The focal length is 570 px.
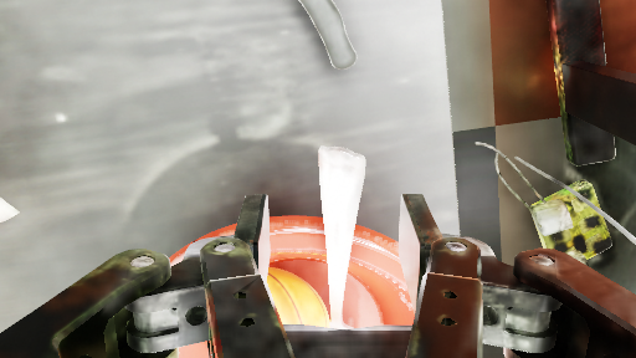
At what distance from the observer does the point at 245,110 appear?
11.35 inches

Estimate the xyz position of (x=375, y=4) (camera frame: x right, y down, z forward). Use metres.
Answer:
(0.028, -0.083, 0.272)

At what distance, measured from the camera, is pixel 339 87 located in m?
0.28

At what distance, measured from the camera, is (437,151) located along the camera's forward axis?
0.964 feet

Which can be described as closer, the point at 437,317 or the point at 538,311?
the point at 437,317

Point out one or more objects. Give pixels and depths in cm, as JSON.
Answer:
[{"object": "fork", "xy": [340, 189], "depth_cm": 21.9}]

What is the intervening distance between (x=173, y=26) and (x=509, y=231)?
938 millimetres

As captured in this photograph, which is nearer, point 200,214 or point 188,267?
point 188,267

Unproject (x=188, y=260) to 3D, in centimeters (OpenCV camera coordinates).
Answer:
(-3.2, 2.0, 14.2)

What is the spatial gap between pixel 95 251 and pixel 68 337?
22.2 centimetres

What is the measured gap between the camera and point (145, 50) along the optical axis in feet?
0.92

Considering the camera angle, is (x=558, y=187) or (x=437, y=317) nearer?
(x=437, y=317)

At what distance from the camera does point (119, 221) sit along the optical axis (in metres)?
0.31

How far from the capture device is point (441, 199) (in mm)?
302

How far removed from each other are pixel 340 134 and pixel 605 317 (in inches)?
7.63

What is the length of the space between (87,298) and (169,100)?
7.33 inches

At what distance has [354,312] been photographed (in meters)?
0.32

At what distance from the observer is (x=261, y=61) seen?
0.28 metres
